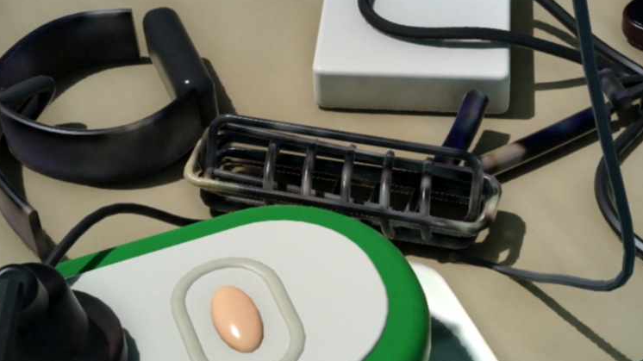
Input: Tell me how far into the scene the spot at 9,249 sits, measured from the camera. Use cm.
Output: Depth: 38.5 centimeters.
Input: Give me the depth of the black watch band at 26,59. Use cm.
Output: Depth: 42.8 centimeters.
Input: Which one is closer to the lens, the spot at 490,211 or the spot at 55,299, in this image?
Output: The spot at 55,299 is nearer.
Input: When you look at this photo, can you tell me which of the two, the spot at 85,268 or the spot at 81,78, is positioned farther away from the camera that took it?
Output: The spot at 81,78 lies farther out.
